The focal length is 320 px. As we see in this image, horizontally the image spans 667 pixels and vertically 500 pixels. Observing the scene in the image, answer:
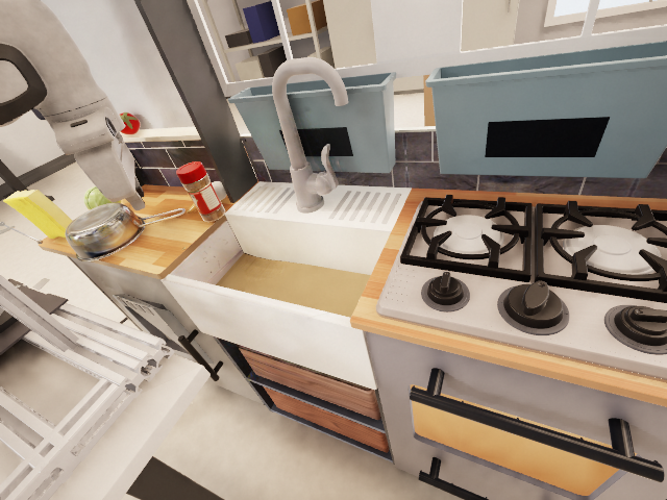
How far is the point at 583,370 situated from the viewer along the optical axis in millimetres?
266

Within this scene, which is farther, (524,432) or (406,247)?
(406,247)

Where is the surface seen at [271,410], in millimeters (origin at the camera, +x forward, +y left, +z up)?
(831, 162, -419)

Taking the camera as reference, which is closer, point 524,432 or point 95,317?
point 524,432

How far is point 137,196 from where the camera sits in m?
0.532

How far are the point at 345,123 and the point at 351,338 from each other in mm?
293

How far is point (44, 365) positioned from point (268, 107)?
1.521 ft

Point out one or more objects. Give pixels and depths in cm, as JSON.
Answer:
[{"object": "tap spout", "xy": [279, 97], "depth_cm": 43.5}, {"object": "knob", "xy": [535, 298], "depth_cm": 28.8}, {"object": "spice jar", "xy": [202, 193], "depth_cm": 54.5}, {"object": "silver pot", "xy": [93, 236], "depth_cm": 54.3}, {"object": "yellow sponge", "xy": [36, 214], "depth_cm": 61.2}]

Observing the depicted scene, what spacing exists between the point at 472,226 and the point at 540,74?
17.0 centimetres

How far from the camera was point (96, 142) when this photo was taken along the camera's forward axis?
1.421ft

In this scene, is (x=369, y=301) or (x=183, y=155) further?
(x=183, y=155)

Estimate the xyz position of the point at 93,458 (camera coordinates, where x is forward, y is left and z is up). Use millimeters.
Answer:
(308, 232, -202)

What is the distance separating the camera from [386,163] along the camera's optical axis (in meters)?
0.477

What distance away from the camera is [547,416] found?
0.324 metres

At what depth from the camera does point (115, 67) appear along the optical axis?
0.580 meters

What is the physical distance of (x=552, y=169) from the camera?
0.390 m

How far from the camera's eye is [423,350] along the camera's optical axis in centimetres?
33.7

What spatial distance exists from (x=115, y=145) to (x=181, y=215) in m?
0.188
